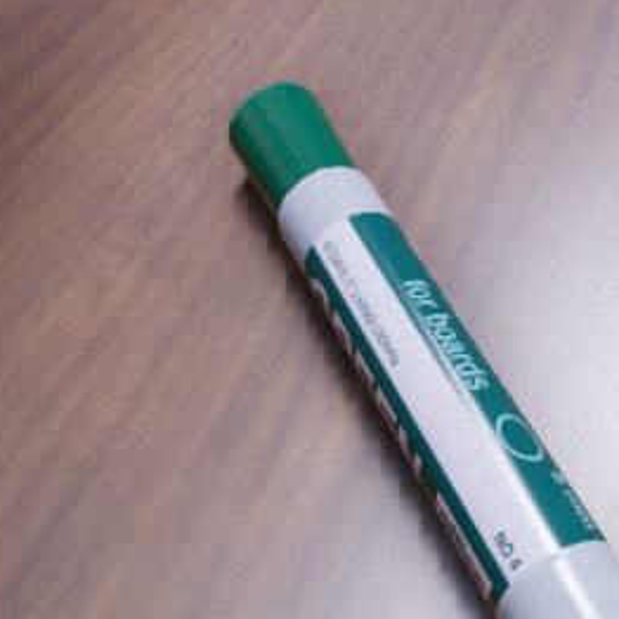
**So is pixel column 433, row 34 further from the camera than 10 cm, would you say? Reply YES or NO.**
YES

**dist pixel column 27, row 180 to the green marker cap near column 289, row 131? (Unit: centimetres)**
6.0 cm

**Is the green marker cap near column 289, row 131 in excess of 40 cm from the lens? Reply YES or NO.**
NO

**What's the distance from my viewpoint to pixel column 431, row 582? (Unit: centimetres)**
17.5 cm

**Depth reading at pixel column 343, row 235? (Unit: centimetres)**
19.3 cm

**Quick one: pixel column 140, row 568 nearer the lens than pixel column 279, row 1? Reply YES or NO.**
YES

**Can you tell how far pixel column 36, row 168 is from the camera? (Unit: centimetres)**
24.2 cm

